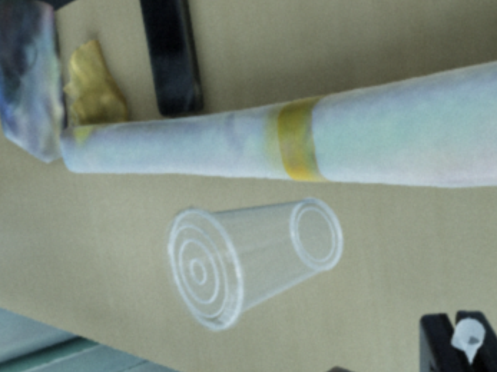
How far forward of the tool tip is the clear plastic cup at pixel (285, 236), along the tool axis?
approx. 347 mm
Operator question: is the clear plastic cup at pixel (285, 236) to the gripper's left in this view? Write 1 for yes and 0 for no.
1
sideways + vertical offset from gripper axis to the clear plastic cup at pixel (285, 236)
left: 58 mm, then down: 68 mm
